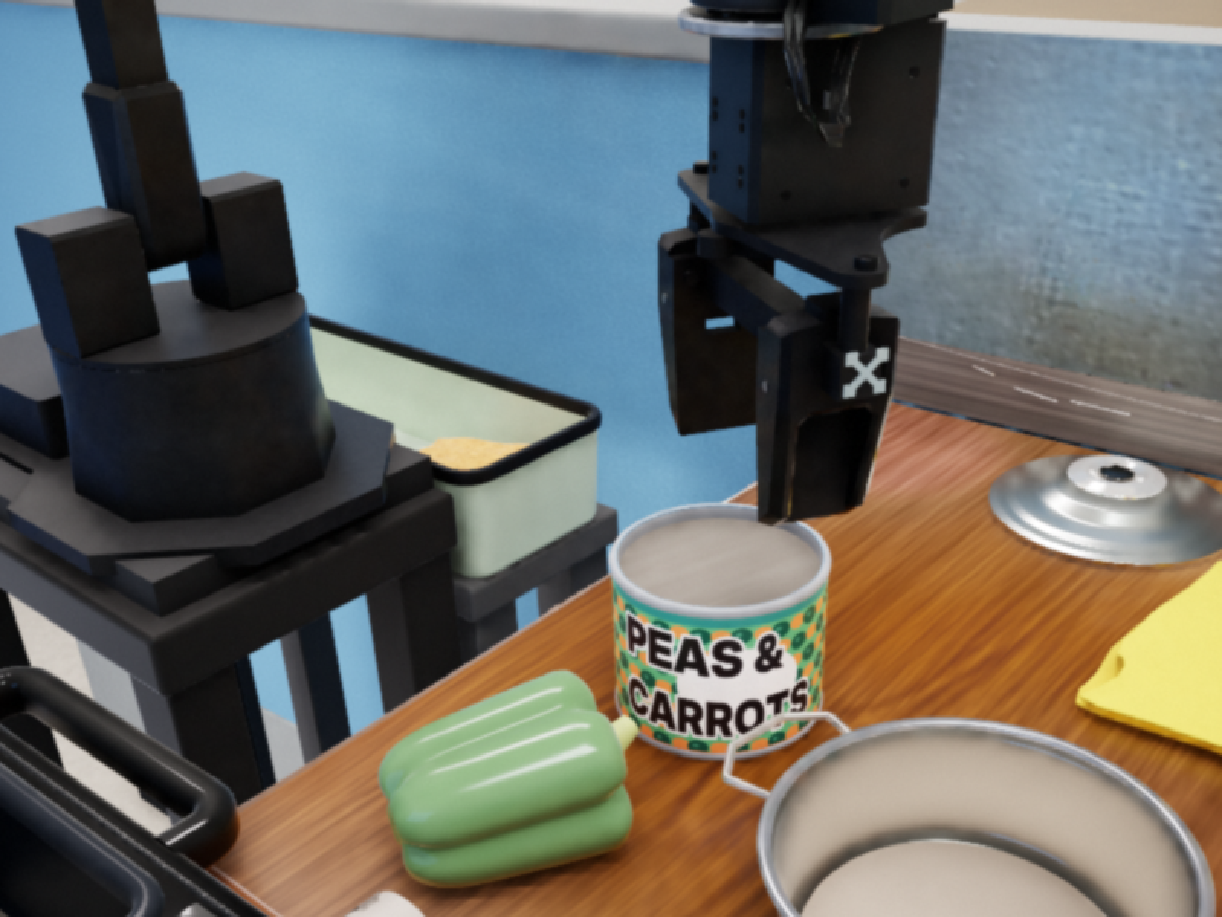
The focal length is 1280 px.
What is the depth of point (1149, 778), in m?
0.362
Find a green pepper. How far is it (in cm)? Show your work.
Position in the image: (562, 803)
Edges: (388, 814), (626, 749)
Apparent size = √((626 − 388)² + (814 − 749)²) = 247 px
True size ≈ 6.1 cm
Distance = focal length × true size / apparent size = 1280 × 6.1 / 247 = 31.6 cm
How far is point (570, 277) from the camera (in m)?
0.702
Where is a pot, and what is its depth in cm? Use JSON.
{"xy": [1042, 865], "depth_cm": 33.0}
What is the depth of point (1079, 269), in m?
0.521
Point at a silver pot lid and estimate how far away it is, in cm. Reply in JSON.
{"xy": [1190, 526], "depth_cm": 47.2}
